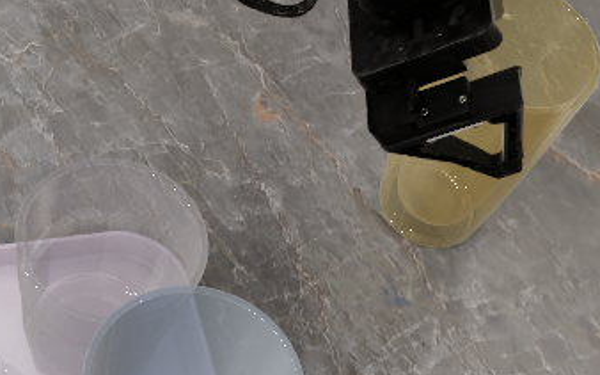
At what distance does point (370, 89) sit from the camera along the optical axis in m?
0.60

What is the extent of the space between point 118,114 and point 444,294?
202 millimetres

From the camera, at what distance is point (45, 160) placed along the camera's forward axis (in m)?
0.72

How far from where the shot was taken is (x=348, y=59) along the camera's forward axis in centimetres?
80.9

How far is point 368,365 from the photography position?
0.69 metres

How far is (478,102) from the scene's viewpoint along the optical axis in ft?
1.93

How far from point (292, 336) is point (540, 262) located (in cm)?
15.4

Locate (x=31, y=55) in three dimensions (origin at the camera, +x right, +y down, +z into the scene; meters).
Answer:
(-0.150, -0.073, 0.756)

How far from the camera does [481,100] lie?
58.9 centimetres

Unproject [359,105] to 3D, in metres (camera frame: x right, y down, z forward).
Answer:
(0.034, -0.047, 0.791)

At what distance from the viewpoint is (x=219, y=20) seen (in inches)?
31.62

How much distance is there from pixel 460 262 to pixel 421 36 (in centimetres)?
19.3

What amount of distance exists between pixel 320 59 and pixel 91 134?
150 millimetres

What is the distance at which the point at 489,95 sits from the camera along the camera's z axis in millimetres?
588

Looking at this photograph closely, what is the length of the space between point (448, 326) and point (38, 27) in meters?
0.28

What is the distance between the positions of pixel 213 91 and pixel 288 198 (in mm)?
79

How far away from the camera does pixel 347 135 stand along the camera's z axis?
776 millimetres

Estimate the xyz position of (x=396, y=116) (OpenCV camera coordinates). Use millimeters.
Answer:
(42, -31, 593)
